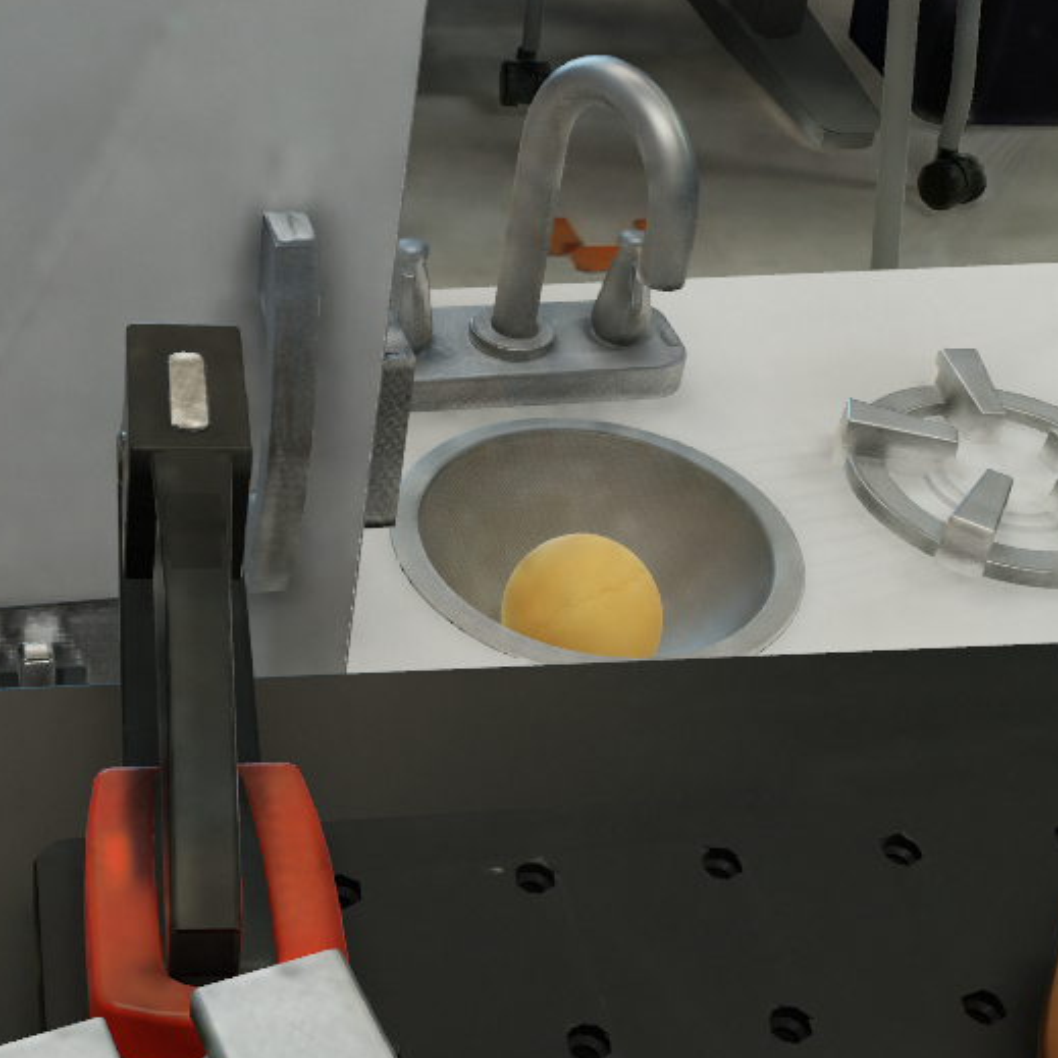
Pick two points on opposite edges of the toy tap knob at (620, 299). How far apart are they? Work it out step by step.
Actual span ≈ 5.1 cm
Edge pixels: (620, 232), (620, 346)
Apparent span = 346 − 232 = 114 px
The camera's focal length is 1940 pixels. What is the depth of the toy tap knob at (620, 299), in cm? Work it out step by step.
Distance from the camera = focal length × actual span ÷ apparent span = 1940 × 5.1 ÷ 114 = 86.8 cm
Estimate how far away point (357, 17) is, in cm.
49.8
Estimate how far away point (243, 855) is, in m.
0.236
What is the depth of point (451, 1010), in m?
0.232
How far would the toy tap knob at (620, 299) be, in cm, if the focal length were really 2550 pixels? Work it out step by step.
Distance from the camera = focal length × actual span ÷ apparent span = 2550 × 5.1 ÷ 114 = 114.1 cm
